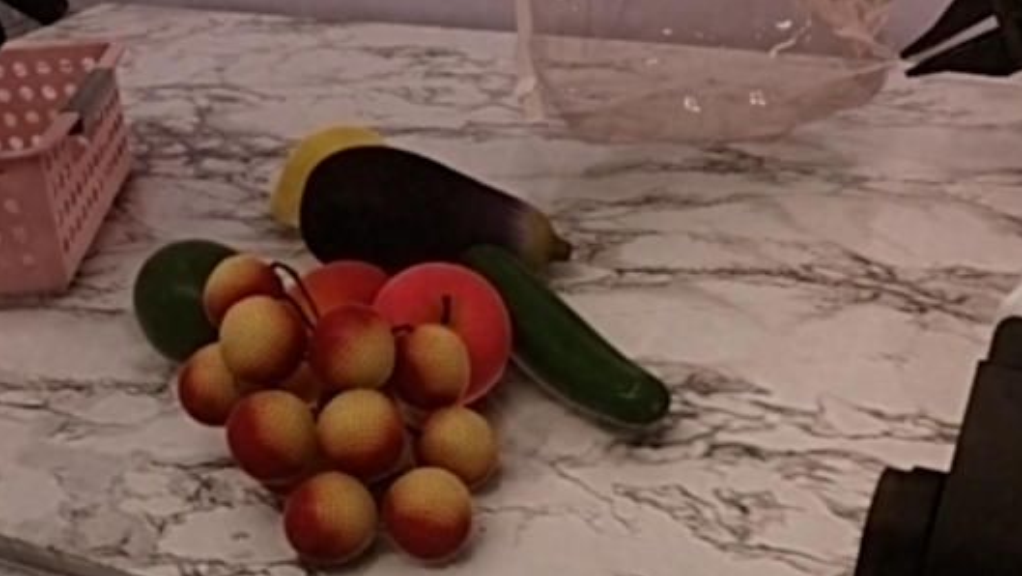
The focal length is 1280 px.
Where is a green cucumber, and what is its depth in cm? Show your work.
Location: (549, 341)
Edge pixels: (531, 375), (581, 315)
Size in the image = sqrt((581 - 531)^2 + (375 - 315)^2) = 78 px
Real size ≈ 3.7 cm
Distance = focal length * real size / size in the image = 1280 * 3.7 / 78 = 60.7 cm
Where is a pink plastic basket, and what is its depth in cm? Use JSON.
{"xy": [45, 194], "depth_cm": 68.0}
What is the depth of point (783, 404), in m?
0.575
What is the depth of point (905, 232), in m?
0.715
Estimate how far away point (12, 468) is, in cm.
57.0
